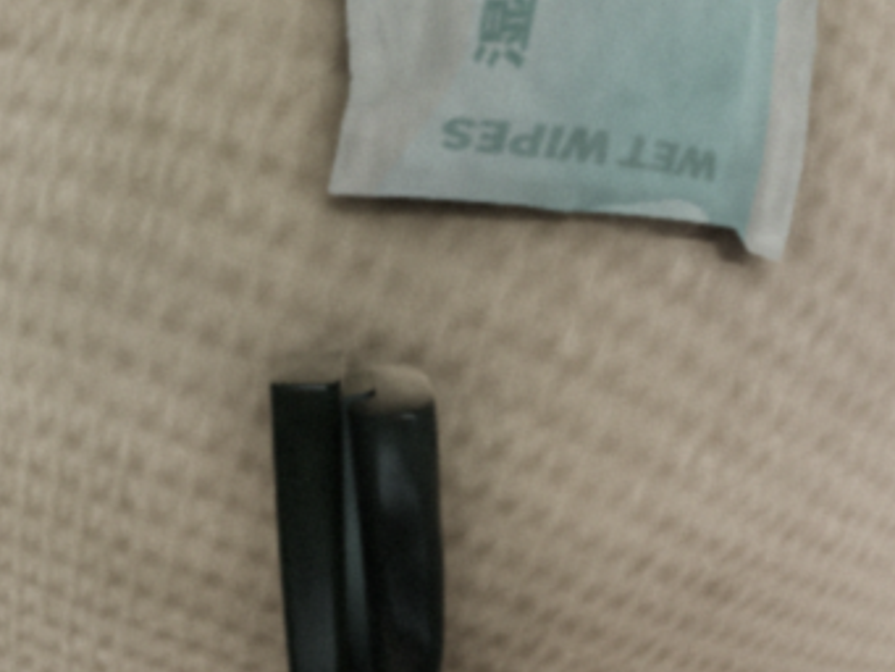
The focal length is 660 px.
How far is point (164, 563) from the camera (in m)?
0.144
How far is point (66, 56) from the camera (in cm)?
11.1
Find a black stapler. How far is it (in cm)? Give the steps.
Position in the image: (355, 521)
Edge pixels: (281, 605), (443, 596)
Size in pixels = √((443 − 281)² + (605 − 596)²) = 162 px
Real size ≈ 2.8 cm
Depth = focal length × real size / size in pixels = 660 × 2.8 / 162 = 11.4 cm
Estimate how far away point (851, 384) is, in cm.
13.0
